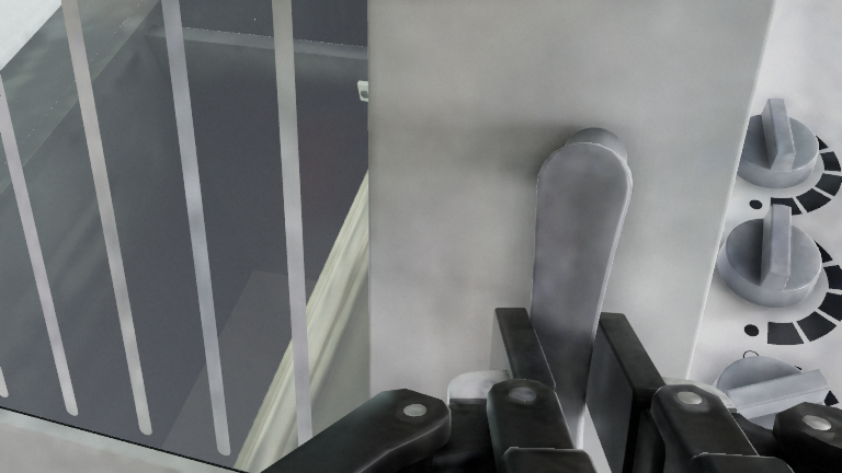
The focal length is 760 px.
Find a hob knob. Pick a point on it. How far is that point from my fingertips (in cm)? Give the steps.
Where the fingertips would meet: pixel (556, 348), depth ≈ 17.3 cm
Hob knob: pixel (754, 264), depth ≈ 32.6 cm
Forward = object depth − fingertip depth = 32.6 − 17.3 = 15.3 cm
Right of the fingertips ≈ 11.2 cm
Down from the fingertips ≈ -1.3 cm
Straight-line distance = √(forward² + right² + down²) = √(15.3² + 11.2² + (-1.3)²) = 19.0 cm
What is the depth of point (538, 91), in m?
0.168
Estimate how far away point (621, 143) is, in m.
0.165
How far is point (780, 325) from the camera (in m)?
0.320
